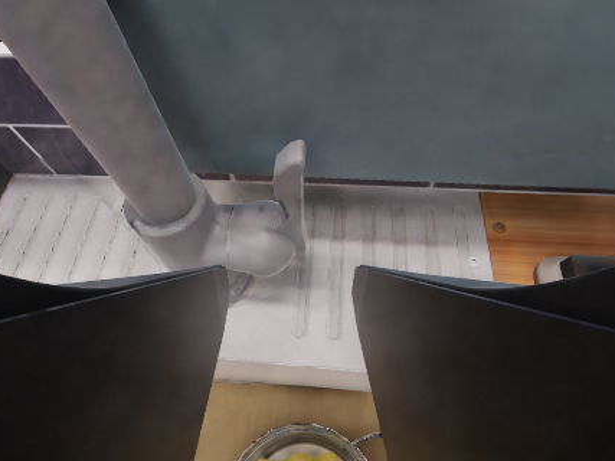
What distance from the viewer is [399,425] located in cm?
7.0

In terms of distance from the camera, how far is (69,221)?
240 mm

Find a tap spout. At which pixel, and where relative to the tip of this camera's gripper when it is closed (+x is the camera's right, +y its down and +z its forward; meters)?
[92, 90], offset (-0.049, -0.049, -0.017)

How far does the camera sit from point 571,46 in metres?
0.11

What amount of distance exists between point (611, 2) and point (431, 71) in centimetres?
4.4

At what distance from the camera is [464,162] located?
0.554 feet

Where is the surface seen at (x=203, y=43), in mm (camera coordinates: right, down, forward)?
(-32, -58, 116)

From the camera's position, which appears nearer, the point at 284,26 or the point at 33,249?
the point at 284,26

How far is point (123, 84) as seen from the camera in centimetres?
9.8

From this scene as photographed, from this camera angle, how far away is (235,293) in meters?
0.21

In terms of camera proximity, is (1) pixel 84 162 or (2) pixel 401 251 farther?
(1) pixel 84 162

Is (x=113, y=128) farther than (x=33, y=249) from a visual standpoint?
No

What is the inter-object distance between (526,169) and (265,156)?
11.7 centimetres

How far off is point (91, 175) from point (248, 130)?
15.8cm

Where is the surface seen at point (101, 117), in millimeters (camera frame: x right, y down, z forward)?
(-56, -31, 100)

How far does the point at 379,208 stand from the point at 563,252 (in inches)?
4.11

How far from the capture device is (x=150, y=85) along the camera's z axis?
13.5cm

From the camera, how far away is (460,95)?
0.427 ft
